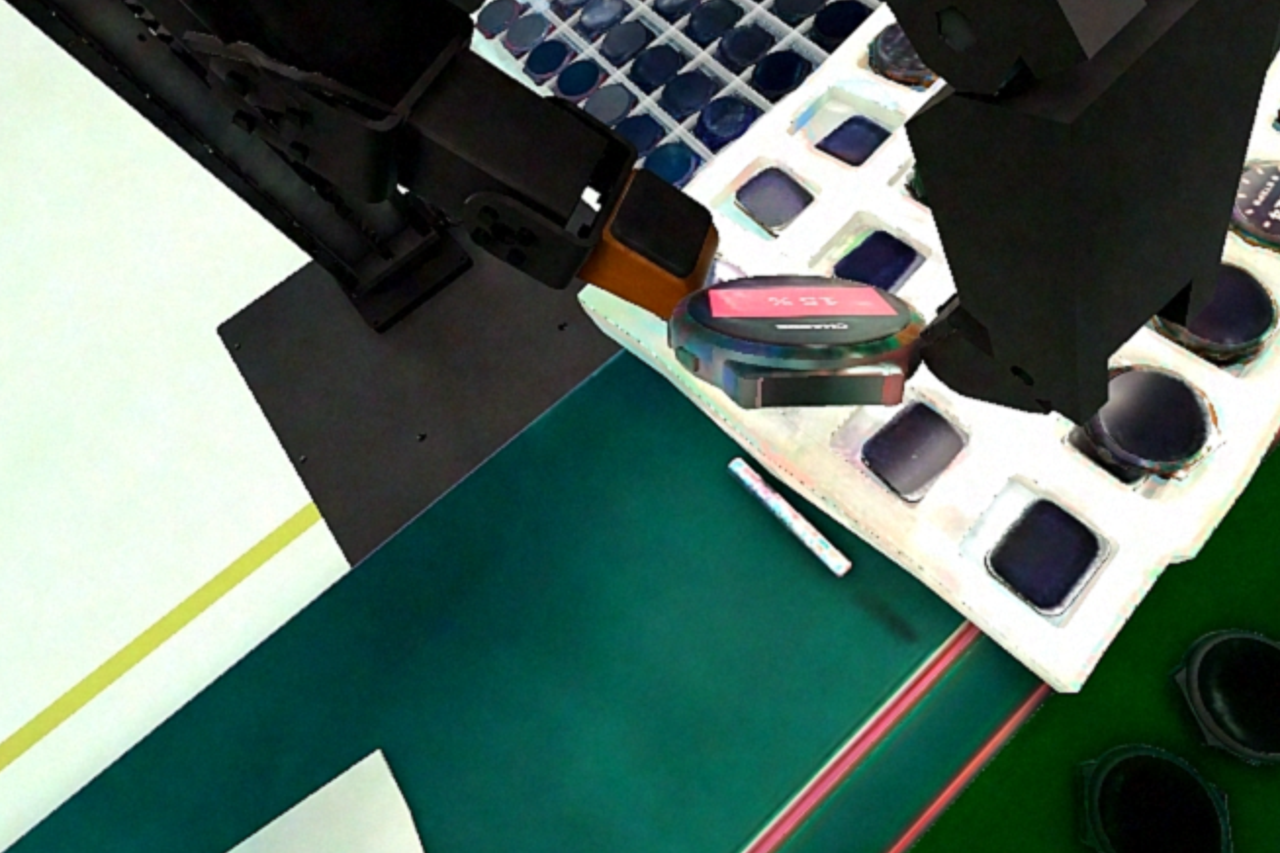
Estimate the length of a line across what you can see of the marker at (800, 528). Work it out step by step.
Real span ≈ 8.3 cm
Opposite edges: (731, 461), (845, 571)
Apparent span = √((845 − 731)² + (571 − 461)²) = 158 px
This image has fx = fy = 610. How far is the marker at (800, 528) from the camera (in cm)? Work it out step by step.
Distance = focal length × real span ÷ apparent span = 610 × 8.3 ÷ 158 = 32.0 cm
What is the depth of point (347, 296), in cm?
88.4
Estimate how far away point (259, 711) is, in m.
0.330
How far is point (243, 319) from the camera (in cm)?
91.2
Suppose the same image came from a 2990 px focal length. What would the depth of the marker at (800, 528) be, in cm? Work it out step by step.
Distance = focal length × real span ÷ apparent span = 2990 × 8.3 ÷ 158 = 157.1 cm
